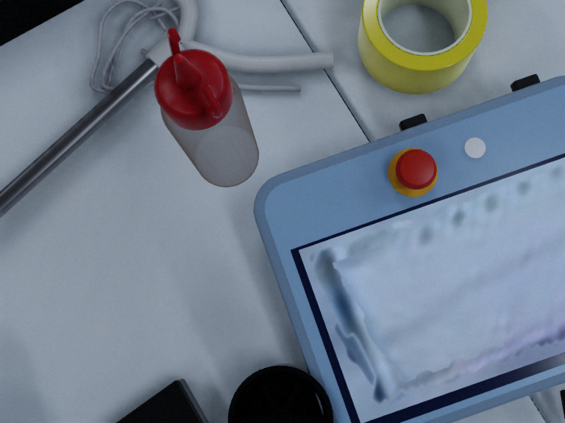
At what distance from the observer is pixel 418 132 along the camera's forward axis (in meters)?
0.53

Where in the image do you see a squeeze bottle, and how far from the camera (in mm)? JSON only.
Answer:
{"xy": [231, 150], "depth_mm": 486}

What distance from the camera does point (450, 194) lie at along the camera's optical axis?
0.52 metres

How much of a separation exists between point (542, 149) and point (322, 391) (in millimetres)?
261

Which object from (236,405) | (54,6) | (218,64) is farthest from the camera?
(54,6)

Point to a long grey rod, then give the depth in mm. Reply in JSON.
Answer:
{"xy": [16, 192], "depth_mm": 567}

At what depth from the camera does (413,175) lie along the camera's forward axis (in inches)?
19.92

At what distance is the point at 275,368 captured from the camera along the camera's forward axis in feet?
1.68

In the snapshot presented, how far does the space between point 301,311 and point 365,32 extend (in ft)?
0.78

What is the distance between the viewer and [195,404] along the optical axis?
538 millimetres

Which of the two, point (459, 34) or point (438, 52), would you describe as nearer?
point (438, 52)

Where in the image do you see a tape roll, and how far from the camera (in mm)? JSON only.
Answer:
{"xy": [468, 26], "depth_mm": 539}

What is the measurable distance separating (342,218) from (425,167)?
7.6 cm

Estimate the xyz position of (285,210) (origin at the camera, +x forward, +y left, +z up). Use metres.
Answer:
(0.527, -0.003, 0.001)

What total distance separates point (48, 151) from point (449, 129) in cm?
34.4

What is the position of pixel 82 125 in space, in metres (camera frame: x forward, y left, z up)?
(0.576, 0.177, 0.076)

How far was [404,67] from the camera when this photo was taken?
0.54 metres

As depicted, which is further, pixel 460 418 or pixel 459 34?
pixel 459 34

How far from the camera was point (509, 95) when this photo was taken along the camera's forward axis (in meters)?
0.53

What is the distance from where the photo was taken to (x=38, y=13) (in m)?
1.37
